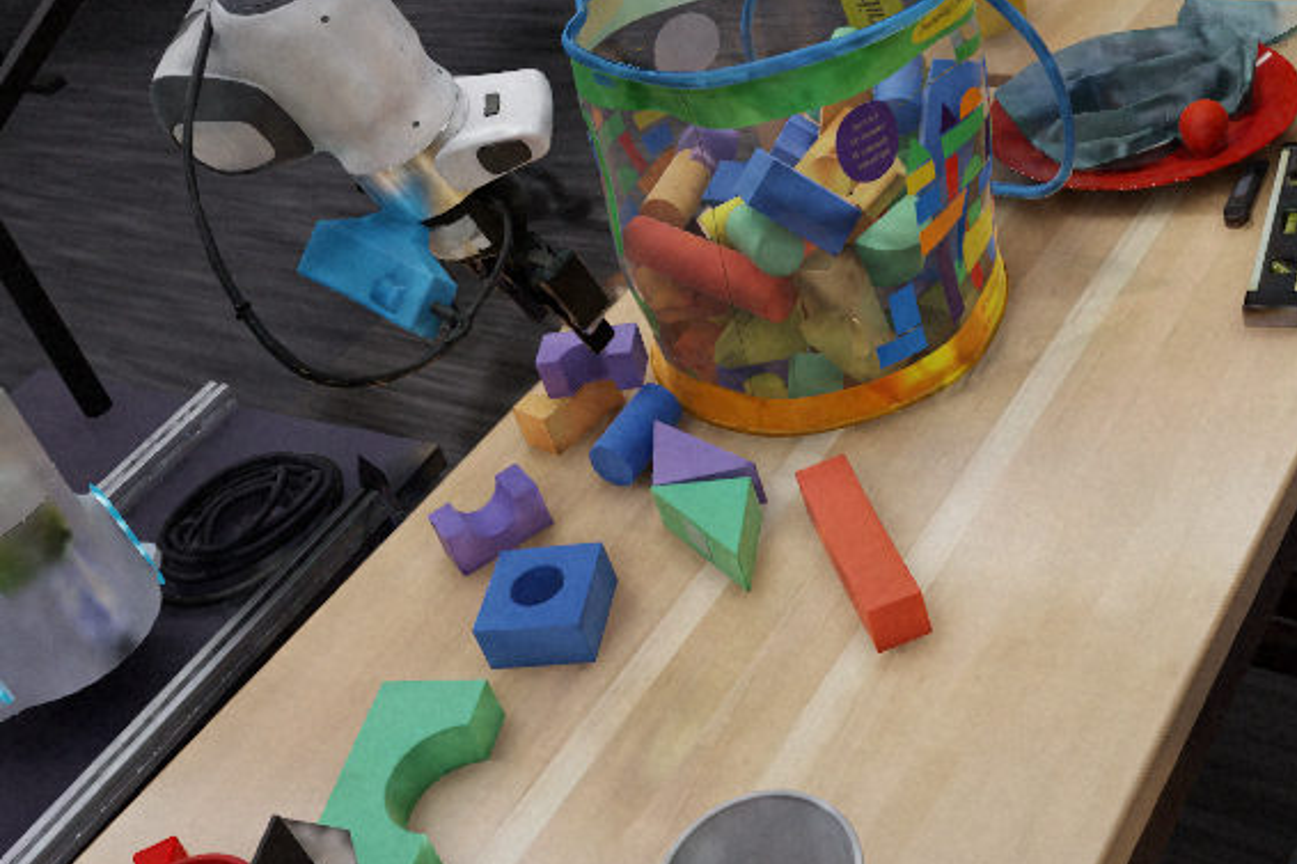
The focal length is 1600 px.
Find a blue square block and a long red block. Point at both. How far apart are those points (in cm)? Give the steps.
Blue square block: pixel (551, 580), depth ~ 109.2 cm
Long red block: pixel (821, 489), depth ~ 107.3 cm
Offset across the image ~ 19.4 cm
Depth offset = 109.2 - 107.3 = 1.9 cm
Straight-line distance = sqrt(offset across the image**2 + depth offset**2) = sqrt(19.4**2 + 1.9**2) = 19.5 cm
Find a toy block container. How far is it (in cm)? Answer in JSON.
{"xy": [828, 218], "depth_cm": 107.7}
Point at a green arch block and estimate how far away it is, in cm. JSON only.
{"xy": [376, 814], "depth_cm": 94.5}
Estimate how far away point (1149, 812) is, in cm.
89.0
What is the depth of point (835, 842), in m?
0.776
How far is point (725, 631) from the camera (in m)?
1.043
